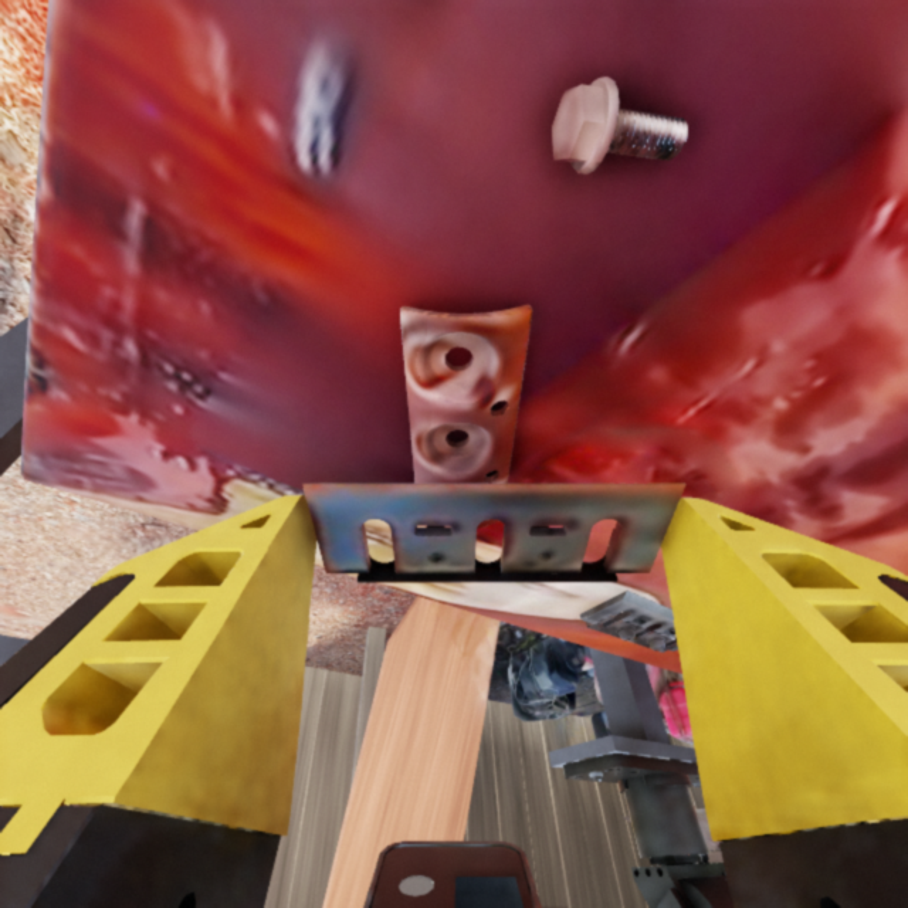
**Gripper aimed at the metal plate at (488, 373), within 4 cm?**
yep

**Does the loose bolt at (588, 108) lie on the left-hand or right-hand side of the gripper?**
right

**tcp to the loose bolt at (588, 108) along the approach axis, how far**
1.8 cm

